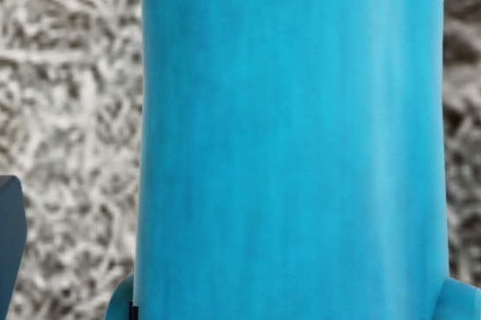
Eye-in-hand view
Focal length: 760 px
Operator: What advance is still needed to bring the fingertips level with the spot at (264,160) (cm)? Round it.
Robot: 1 cm from the fingertips.
